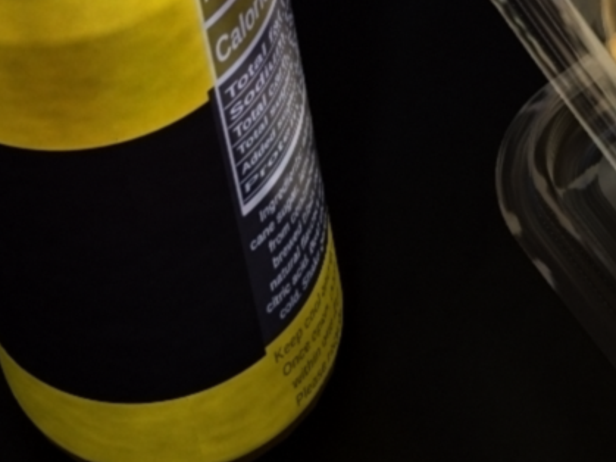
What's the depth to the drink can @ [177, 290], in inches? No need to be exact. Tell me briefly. The estimated depth of the drink can @ [177, 290] from the camera is 18 inches.
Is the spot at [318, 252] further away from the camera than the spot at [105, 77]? Yes
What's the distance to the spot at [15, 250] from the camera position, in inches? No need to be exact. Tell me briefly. In camera coordinates, the spot at [15, 250] has a depth of 18 inches.
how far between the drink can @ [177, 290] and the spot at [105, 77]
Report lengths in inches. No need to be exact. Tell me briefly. distance from the drink can @ [177, 290] to the spot at [105, 77] is roughly 2 inches
